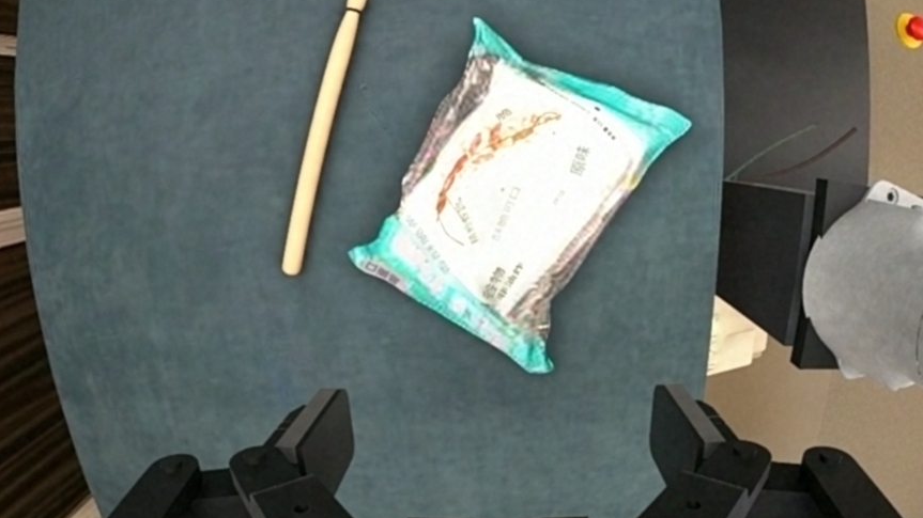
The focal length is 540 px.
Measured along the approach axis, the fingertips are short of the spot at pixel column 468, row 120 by 9.3 inches.
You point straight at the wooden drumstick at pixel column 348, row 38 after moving 4.7 inches to the left and 7.0 inches up.
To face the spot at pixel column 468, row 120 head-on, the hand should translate 0.9 inches to the left and 4.1 inches up.
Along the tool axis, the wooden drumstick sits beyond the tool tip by 10.5 inches.
